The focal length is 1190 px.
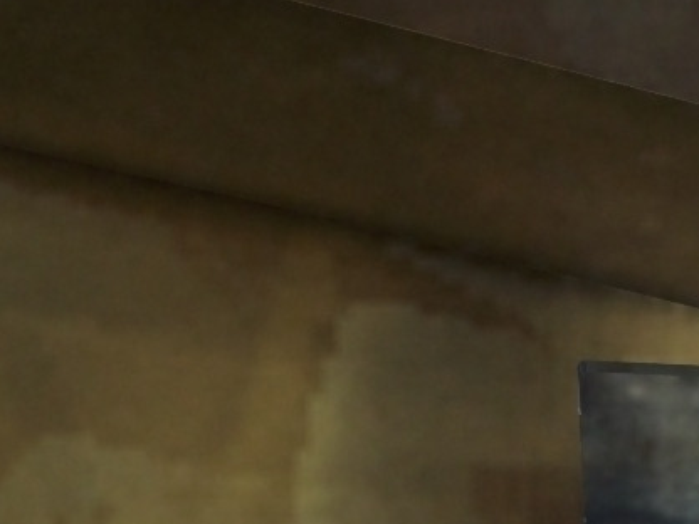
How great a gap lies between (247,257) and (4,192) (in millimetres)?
42

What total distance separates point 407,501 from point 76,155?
3.24 inches

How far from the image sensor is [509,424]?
19.7cm

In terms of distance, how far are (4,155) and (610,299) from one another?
4.27 inches

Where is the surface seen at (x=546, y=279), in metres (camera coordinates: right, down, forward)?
(0.035, 0.003, 0.209)

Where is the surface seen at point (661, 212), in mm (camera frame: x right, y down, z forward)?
(49, -8, 182)

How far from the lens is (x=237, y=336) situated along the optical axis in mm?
202

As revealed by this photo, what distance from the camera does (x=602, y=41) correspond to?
5.33 inches

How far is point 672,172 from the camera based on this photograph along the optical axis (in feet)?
0.56

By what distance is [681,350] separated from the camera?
0.20m

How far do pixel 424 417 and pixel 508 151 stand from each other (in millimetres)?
48

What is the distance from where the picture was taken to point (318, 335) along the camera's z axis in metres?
0.20

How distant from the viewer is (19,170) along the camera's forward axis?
0.21 metres

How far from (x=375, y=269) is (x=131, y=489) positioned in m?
0.05

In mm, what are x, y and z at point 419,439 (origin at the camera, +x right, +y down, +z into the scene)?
(12, 29, 195)

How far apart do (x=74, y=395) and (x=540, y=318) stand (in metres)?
0.08

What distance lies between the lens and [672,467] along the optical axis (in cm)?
15.1

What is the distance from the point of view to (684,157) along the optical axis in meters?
0.17
